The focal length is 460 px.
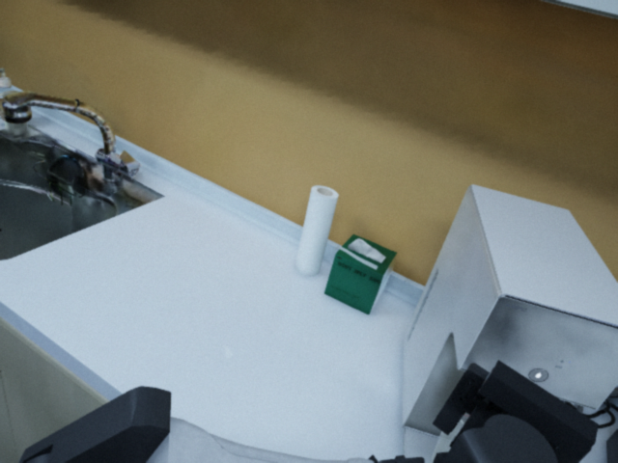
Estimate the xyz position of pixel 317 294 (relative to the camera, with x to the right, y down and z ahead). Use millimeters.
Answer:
(19, 147, 1072)

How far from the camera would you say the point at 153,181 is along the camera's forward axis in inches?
53.41

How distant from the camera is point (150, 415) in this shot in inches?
11.09

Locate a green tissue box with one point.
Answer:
(350, 271)

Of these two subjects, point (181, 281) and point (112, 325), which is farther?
point (181, 281)

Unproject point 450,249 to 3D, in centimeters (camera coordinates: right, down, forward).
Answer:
(24.7, 3.1, 80.7)

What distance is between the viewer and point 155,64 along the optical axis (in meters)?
1.282

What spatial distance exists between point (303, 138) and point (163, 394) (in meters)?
0.902

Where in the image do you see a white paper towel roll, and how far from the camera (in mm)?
[304, 266], 1111 mm

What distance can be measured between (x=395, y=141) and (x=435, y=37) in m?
0.223

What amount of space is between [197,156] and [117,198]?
24.8cm

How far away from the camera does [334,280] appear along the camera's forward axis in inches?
41.38

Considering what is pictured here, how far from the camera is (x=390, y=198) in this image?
1.076 m

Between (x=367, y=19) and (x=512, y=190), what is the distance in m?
0.459

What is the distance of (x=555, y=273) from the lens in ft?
1.928

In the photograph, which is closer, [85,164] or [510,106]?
[510,106]

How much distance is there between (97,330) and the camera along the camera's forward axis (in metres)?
0.849

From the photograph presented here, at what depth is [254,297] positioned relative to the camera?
1.017m

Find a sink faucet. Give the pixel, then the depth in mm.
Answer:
(17, 104), 1061 mm

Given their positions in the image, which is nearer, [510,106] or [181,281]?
[510,106]
